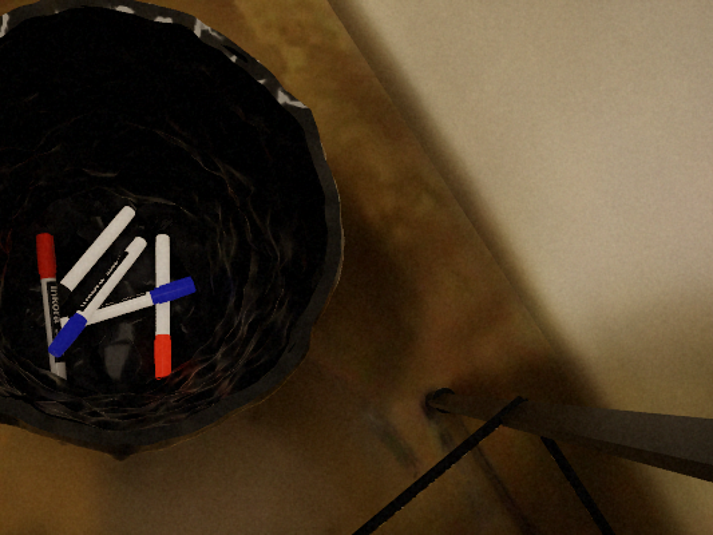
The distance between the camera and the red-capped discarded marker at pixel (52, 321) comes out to 81 cm.
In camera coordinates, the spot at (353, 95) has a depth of 99 cm.
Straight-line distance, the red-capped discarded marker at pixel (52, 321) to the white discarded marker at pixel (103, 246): 9 cm.
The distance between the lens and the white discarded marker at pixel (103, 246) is 85 cm.
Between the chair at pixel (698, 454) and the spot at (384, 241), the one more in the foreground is the chair at pixel (698, 454).
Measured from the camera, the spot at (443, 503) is 92 cm away.
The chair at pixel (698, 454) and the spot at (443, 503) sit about 49 cm from each other.
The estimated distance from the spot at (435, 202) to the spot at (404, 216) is 4 cm.
